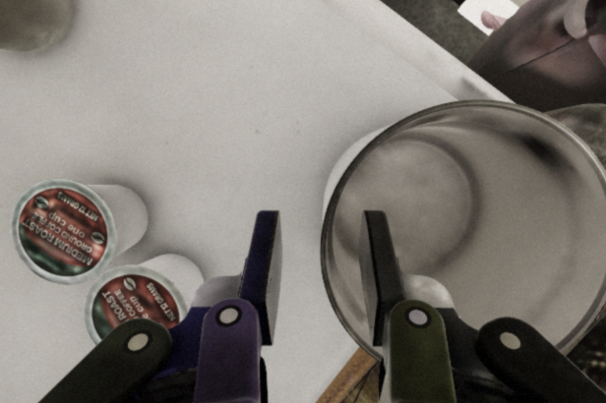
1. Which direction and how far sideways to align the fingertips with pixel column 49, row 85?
14.9 cm to the left
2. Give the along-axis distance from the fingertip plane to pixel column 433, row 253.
5.3 cm
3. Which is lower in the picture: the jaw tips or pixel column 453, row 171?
The jaw tips
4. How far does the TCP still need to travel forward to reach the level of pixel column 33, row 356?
3.0 cm
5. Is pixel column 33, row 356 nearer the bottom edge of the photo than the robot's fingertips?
Yes
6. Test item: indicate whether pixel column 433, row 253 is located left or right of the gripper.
Right
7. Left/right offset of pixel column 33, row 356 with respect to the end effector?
17.4 cm to the left
